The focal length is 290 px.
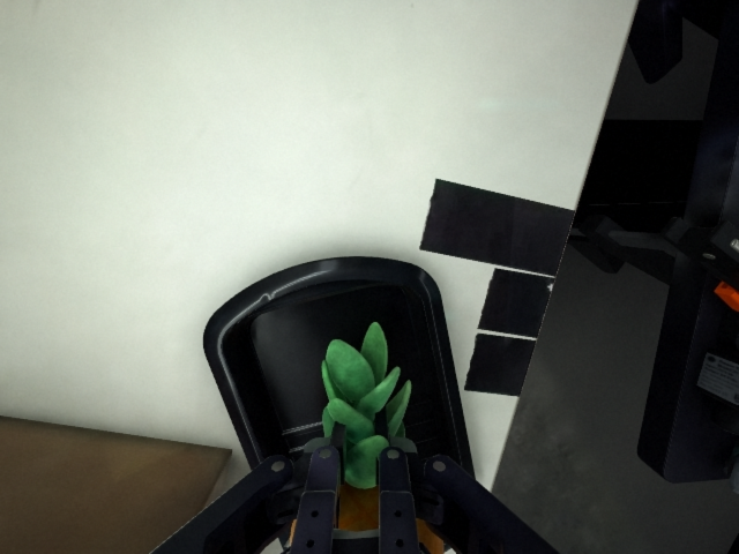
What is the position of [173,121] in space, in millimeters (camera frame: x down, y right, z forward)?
(-95, -120, 179)

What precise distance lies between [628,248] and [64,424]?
0.47 meters

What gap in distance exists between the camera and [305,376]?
0.22 metres

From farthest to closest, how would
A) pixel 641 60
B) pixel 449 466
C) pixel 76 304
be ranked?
pixel 641 60, pixel 76 304, pixel 449 466

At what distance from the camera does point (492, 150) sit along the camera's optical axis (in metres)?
0.20

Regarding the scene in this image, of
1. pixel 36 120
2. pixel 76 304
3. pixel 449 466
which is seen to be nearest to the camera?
pixel 449 466

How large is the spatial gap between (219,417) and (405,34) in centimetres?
29.4

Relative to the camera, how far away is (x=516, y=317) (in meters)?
0.22

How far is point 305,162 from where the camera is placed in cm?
19.0

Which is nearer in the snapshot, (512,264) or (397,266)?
(397,266)

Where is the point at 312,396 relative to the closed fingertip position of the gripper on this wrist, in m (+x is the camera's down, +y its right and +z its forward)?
(0.009, -0.039, 0.051)

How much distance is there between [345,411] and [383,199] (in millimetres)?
133

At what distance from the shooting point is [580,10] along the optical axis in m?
0.18

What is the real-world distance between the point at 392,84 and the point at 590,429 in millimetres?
1555

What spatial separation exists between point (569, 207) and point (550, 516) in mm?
1678

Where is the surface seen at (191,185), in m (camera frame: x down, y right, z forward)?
(-0.059, -0.115, 0.187)

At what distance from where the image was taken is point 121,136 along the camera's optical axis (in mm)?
179

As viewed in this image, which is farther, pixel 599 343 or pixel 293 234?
pixel 599 343

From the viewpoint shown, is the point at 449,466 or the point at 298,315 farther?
the point at 298,315

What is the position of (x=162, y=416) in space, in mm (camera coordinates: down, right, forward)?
(105, -156, 219)

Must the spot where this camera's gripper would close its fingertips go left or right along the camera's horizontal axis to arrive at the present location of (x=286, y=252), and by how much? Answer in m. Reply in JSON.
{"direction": "left", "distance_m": 0.053}

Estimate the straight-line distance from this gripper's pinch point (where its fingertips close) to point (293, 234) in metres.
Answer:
0.12

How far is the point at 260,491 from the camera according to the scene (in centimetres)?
10.8

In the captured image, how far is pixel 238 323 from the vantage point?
7.20 inches

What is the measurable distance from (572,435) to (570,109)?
57.05 inches

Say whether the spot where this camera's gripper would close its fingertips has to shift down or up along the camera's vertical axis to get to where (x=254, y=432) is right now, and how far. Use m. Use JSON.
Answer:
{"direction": "down", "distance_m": 0.021}

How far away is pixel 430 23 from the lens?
178 millimetres
